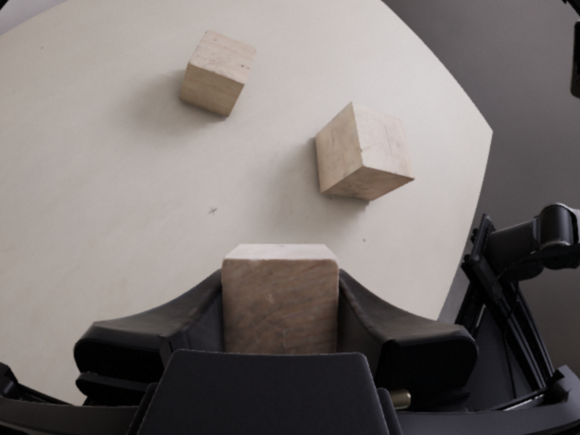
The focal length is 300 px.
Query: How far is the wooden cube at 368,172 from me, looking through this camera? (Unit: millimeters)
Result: It's 293 mm away.
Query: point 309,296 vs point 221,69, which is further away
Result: point 221,69
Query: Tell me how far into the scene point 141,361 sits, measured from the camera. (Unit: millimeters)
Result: Close to 49 mm.
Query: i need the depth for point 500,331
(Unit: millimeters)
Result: Depth: 478 mm.
